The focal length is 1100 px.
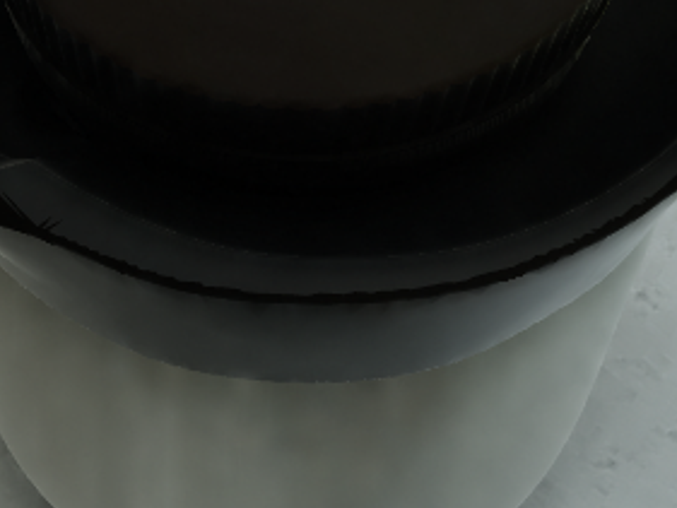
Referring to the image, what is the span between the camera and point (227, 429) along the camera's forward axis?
0.169 meters

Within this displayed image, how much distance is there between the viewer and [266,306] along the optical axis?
124mm

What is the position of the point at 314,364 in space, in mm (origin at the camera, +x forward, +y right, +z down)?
(144, -3, 14)

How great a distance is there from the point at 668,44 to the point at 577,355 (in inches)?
2.18

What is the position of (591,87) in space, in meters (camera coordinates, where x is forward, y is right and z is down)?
(0.158, 0.034, -0.023)

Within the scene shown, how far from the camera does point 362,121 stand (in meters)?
0.132

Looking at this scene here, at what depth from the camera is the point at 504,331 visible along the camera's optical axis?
15.0cm

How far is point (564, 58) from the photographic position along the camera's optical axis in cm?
14.6

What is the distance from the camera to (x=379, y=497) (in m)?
0.197

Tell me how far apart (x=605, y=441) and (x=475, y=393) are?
141 millimetres

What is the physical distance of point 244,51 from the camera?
12.8cm

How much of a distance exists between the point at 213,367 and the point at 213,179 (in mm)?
26

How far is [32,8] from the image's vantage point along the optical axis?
0.134m

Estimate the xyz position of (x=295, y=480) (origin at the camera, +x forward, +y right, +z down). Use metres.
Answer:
(0.185, -0.008, 0.037)

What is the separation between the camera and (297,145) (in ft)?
0.442
